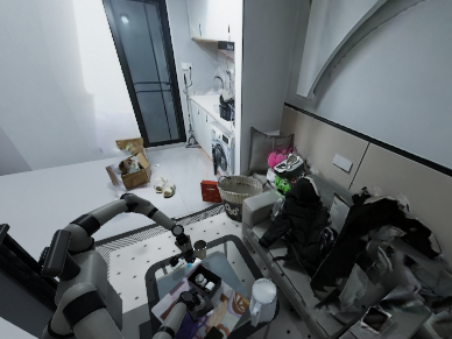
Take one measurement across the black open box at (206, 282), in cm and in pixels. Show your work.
Actual size ≈ 19.7 cm
Opposite edges: (192, 273), (217, 290)
Size in pixels = √((217 − 192)² + (290 − 273)²) = 30 px
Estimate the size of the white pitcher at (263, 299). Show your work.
Actual size ≈ 25.9 cm
Opposite edges: (260, 323), (266, 277)
Size in pixels = √((266 − 260)² + (323 − 277)²) = 46 px
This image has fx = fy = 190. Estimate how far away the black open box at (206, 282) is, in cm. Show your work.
Distance from the camera = focal length × actual size ÷ size in pixels = 190 × 19.7 ÷ 30 = 124.8 cm
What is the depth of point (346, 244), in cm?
120.1
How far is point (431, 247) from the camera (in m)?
1.173
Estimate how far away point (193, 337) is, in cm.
100.8
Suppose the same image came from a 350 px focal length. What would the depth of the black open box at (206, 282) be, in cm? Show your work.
Distance from the camera = focal length × actual size ÷ size in pixels = 350 × 19.7 ÷ 30 = 229.8 cm
